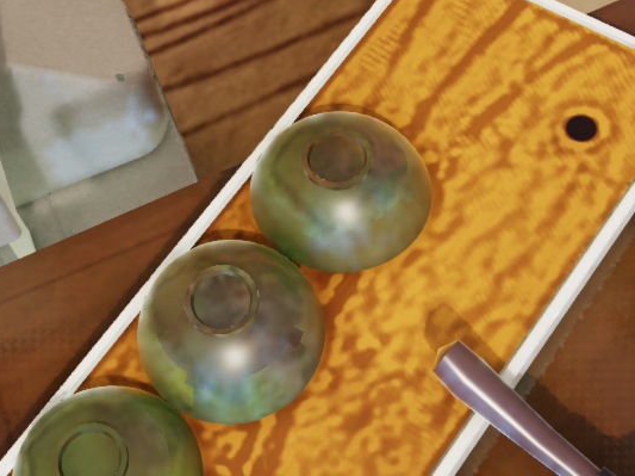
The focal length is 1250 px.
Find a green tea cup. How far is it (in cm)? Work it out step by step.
Location: (230, 310)
Edge pixels: (164, 398), (297, 266)
Size in pixels = √((297 - 164)² + (398 - 266)²) = 187 px
Physical size ≈ 7.9 cm
Distance from the camera = focal length × physical size / size in pixels = 1250 × 7.9 / 187 = 52.8 cm
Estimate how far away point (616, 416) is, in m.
0.520
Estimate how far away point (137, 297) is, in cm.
55.1
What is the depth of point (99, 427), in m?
0.494
